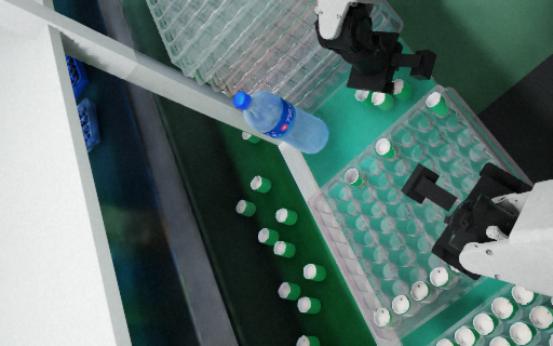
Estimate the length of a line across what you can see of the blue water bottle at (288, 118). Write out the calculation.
True size ~ 7.0 cm
Endpoints: (278, 139), (295, 106)
Apparent size = sqrt((295 - 278)**2 + (139 - 106)**2) = 37 px
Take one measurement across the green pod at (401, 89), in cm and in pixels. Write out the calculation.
True size ~ 3.9 cm
Endpoints: (401, 79), (403, 100)
Apparent size = sqrt((403 - 401)**2 + (100 - 79)**2) = 21 px
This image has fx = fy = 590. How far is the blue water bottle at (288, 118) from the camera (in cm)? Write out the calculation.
Distance = focal length * true size / apparent size = 590 * 7.0 / 37 = 111.6 cm
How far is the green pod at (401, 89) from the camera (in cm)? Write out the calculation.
Distance = focal length * true size / apparent size = 590 * 3.9 / 21 = 109.6 cm
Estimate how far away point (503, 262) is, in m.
0.545
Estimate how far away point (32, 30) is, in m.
0.860
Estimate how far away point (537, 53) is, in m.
1.737
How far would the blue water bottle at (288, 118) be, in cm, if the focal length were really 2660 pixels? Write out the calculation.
Distance = focal length * true size / apparent size = 2660 * 7.0 / 37 = 503.2 cm
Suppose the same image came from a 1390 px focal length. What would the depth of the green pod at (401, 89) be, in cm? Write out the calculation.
Distance = focal length * true size / apparent size = 1390 * 3.9 / 21 = 258.1 cm
